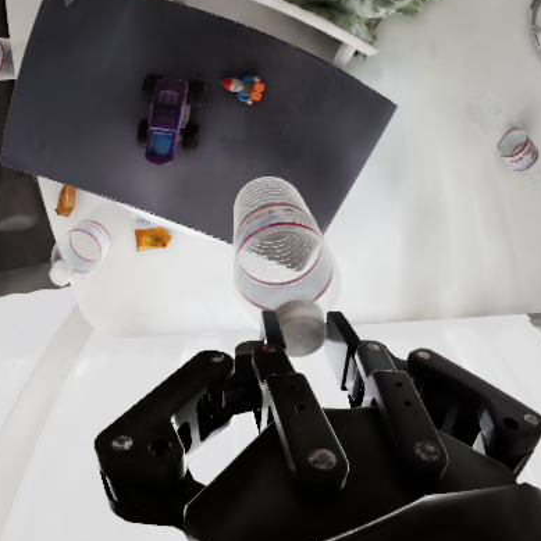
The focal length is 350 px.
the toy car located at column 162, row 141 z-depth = 0.262 m
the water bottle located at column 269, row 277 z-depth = 0.179 m
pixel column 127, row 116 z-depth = 0.288 m
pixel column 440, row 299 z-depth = 0.648 m
